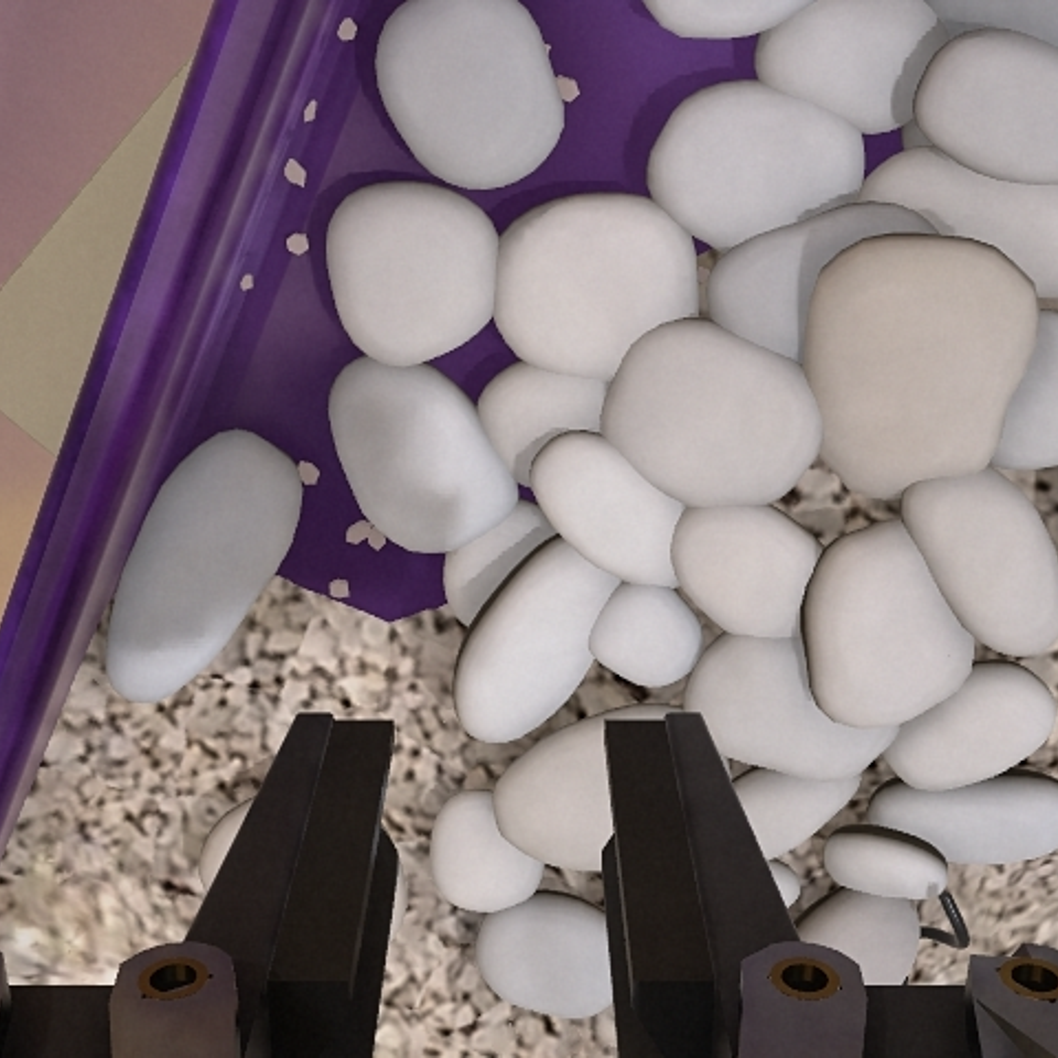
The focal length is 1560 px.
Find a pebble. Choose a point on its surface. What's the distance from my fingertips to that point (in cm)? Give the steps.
Where the fingertips would meet: pixel (499, 801), depth ≈ 19.6 cm
Pebble: pixel (638, 635), depth ≈ 24.7 cm
Forward = object depth - fingertip depth = 24.7 - 19.6 = 5.1 cm
Right of the fingertips ≈ 2.1 cm
Down from the fingertips ≈ -1.7 cm
Distance = sqrt(forward^2 + right^2 + down^2) = sqrt(5.1^2 + 2.1^2 + (-1.7)^2) = 5.8 cm
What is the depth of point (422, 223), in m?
0.23
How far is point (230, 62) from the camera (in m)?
0.18
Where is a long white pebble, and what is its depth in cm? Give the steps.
Location: (230, 519)
Opposite edges: (133, 700), (264, 439)
Apparent size = sqrt((264 - 133)^2 + (700 - 439)^2) = 292 px
True size ≈ 4.8 cm
Distance = focal length * true size / apparent size = 1560 * 4.8 / 292 = 25.6 cm
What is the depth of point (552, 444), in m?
0.24
